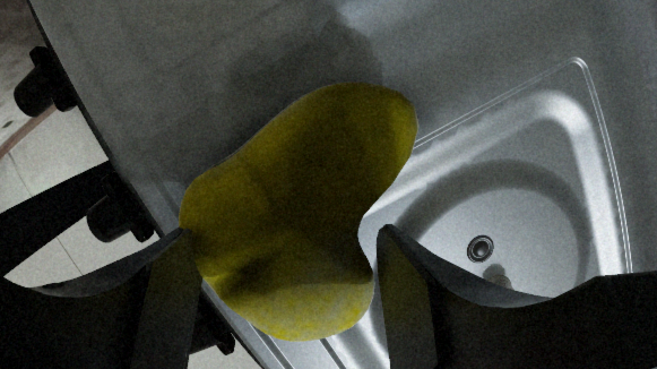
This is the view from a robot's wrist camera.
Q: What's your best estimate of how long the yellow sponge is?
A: Around 88 millimeters
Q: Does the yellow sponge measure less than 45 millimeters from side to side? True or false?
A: False
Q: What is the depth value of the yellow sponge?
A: Around 132 millimeters
